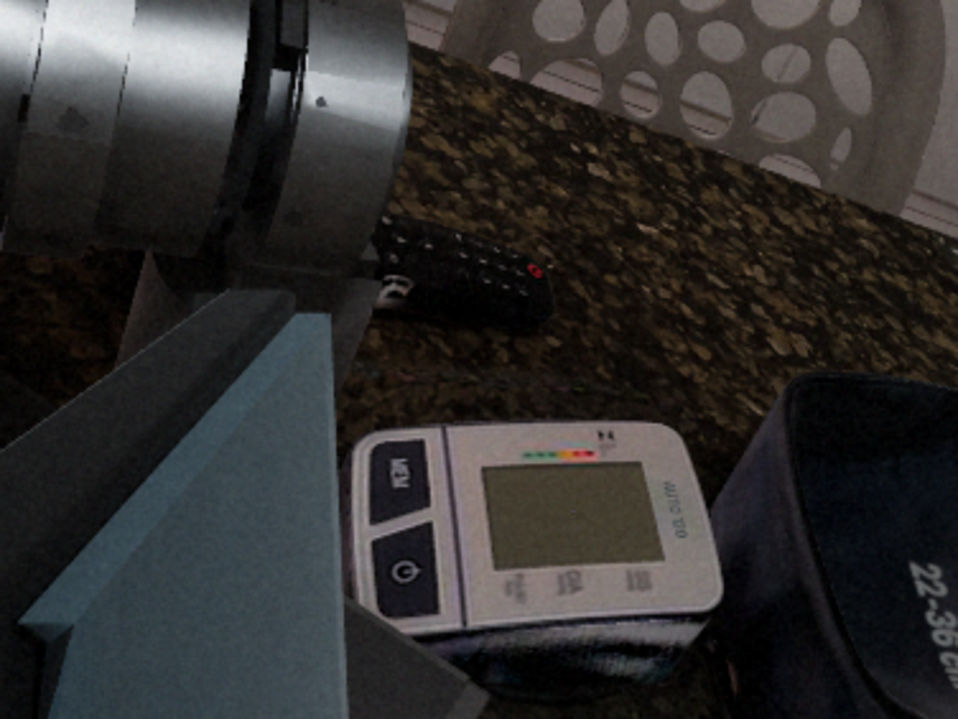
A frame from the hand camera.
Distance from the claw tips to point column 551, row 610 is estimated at 17 in.
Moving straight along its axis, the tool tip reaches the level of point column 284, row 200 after 5 in.
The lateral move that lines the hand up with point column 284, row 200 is 3 in to the left.
